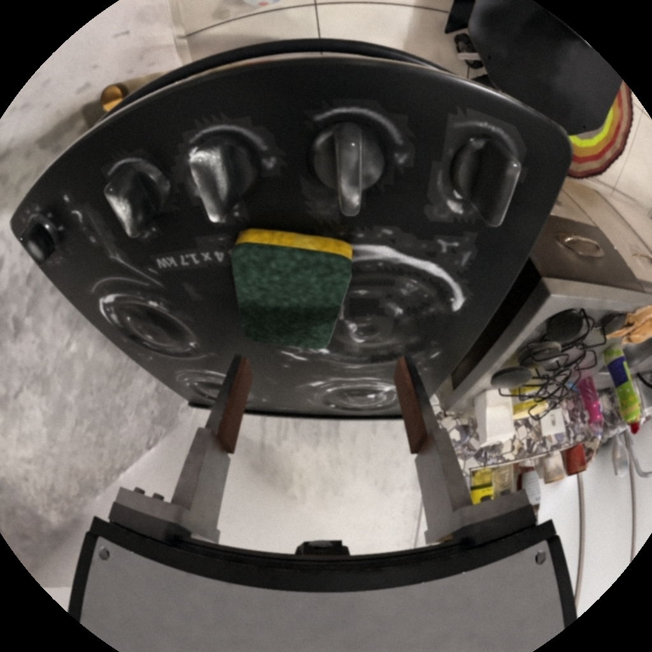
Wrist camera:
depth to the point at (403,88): 83 mm
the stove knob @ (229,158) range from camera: 112 mm
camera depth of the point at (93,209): 133 mm
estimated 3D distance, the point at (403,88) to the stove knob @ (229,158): 92 mm
